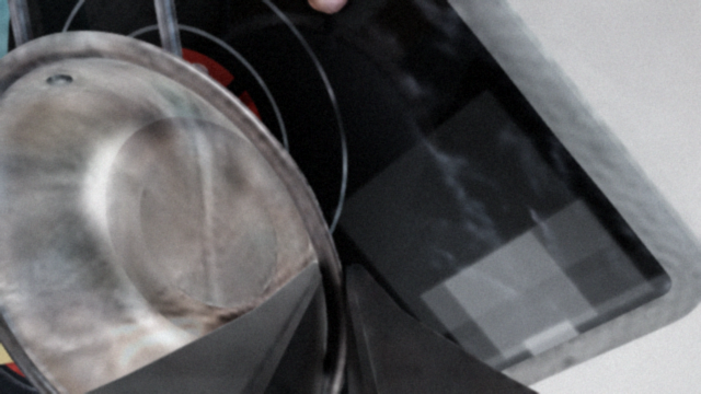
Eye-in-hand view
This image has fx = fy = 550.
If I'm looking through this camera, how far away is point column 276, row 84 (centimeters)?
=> Roughly 13.1 cm from the viewpoint.
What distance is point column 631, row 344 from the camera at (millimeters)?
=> 126 mm or so.
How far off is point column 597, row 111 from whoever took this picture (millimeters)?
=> It's about 112 mm away.
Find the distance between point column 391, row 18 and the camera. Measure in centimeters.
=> About 11.6 cm.
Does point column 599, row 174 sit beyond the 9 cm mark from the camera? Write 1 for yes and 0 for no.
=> 1
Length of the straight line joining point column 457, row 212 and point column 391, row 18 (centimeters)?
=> Close to 4.6 cm.
